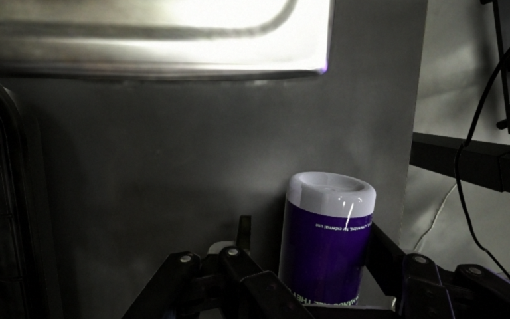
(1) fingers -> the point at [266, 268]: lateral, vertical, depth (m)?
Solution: left: 0.021, down: 0.033, forward: 0.009
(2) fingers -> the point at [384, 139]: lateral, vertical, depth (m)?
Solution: right: 0.055, up: 0.051, forward: 0.022
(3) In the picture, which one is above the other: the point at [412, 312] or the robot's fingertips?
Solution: the robot's fingertips
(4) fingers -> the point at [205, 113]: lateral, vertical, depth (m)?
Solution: left: 0.057, up: 0.069, forward: 0.005
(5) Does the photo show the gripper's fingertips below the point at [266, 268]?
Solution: no
